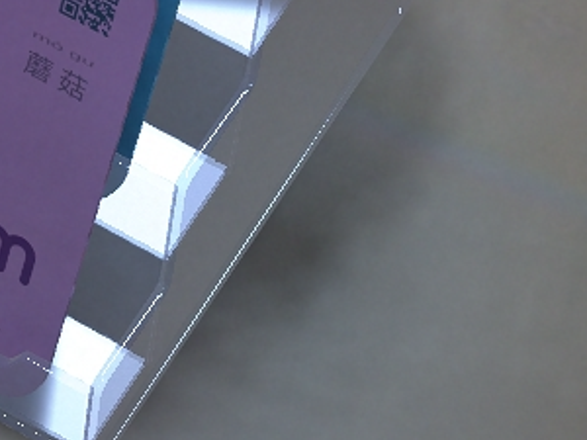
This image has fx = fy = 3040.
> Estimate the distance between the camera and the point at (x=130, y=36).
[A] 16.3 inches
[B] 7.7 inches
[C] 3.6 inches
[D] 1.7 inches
A
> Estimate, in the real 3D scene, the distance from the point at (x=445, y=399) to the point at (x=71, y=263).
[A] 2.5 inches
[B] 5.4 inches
A
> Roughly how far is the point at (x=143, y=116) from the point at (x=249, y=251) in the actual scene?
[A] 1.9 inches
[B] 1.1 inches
A
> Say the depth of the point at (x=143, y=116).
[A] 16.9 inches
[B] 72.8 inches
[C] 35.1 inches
A
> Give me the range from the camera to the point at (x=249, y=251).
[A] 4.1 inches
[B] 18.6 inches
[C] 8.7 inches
B
